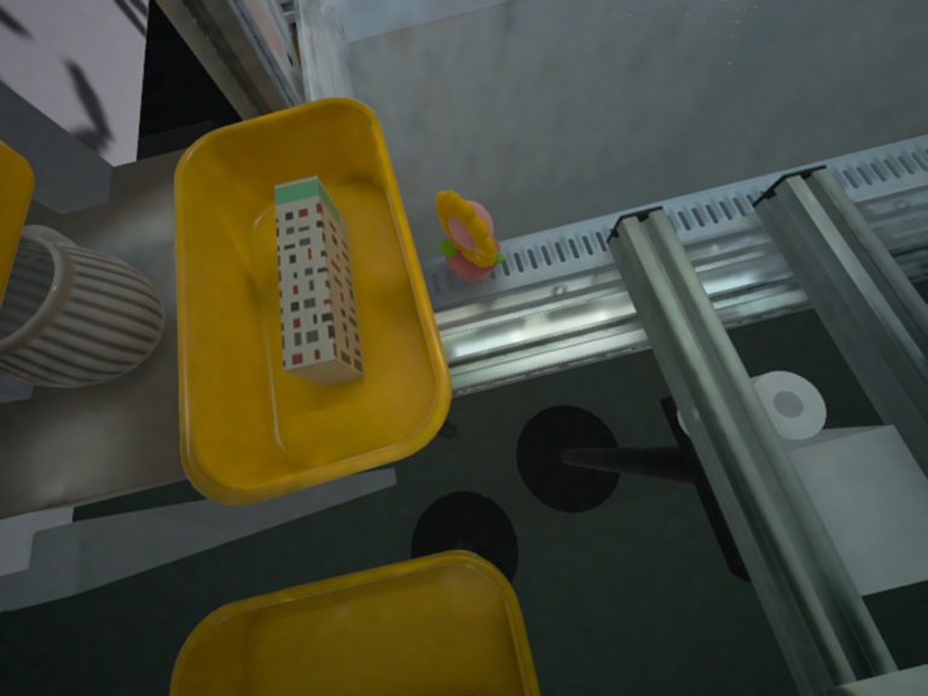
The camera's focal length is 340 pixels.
Any idea how far the toy flower located at (483,255) is from the yellow tub located at (244,404)?
a: 17.6 cm
b: 9.4 cm
Answer:
a
Along its longest axis, how long is the small printed carton located at (307,295)?
a: 7.1 cm
b: 13.9 cm
Answer:
b
I'd like the real length of the toy flower located at (483,255), please.
a: 60.4 cm
b: 6.3 cm
c: 13.4 cm
d: 28.4 cm
Answer:
b
